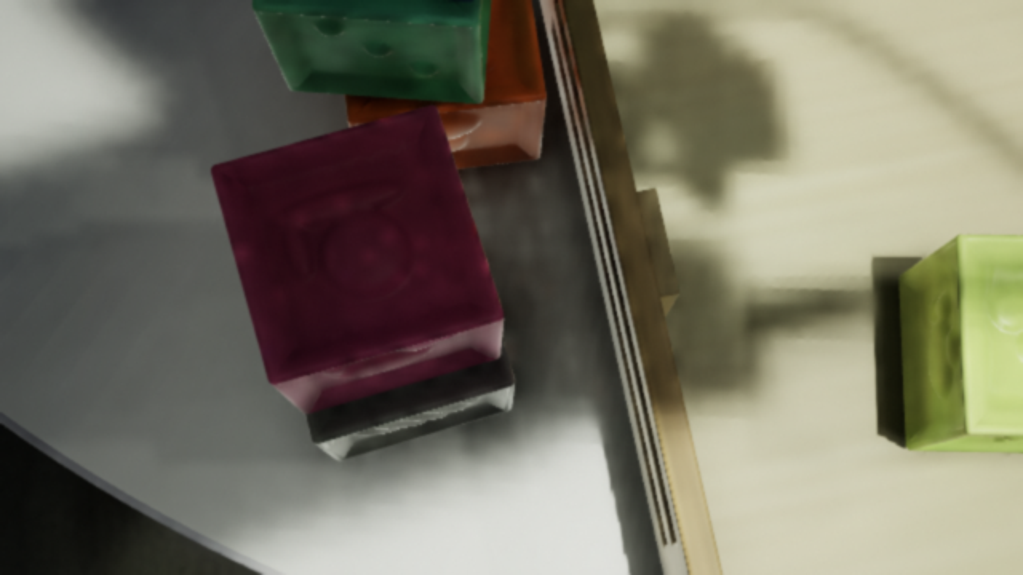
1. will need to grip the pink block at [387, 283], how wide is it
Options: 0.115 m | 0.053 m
0.053 m
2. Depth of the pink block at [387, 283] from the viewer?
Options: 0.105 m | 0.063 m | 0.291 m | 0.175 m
0.291 m
